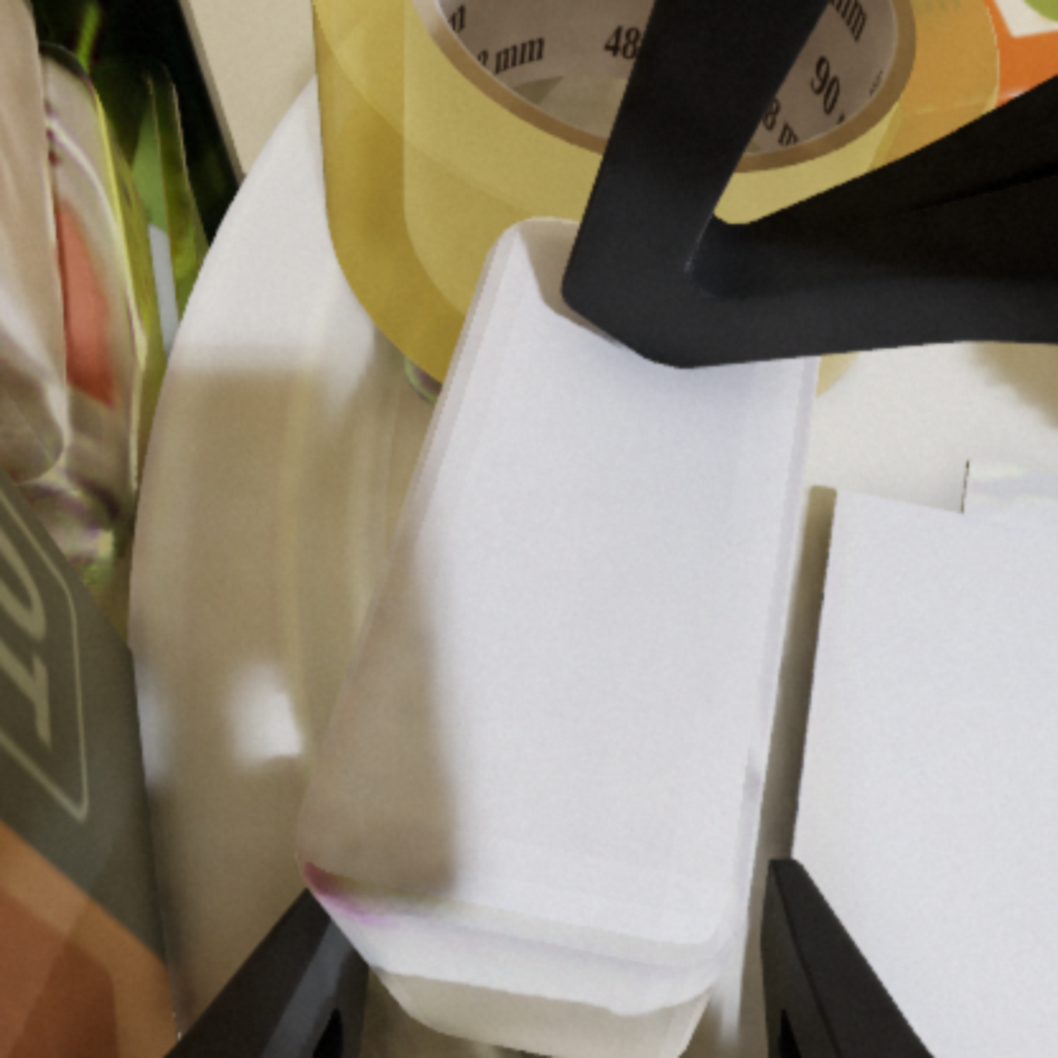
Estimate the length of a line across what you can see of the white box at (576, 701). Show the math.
Real size ≈ 7.9 cm
Opposite edges: (463, 1037), (689, 368)
Apparent size = √((689 - 463)² + (1037 - 368)²) = 706 px
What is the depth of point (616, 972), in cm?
9.6
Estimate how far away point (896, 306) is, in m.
0.10
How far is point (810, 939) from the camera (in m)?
0.11
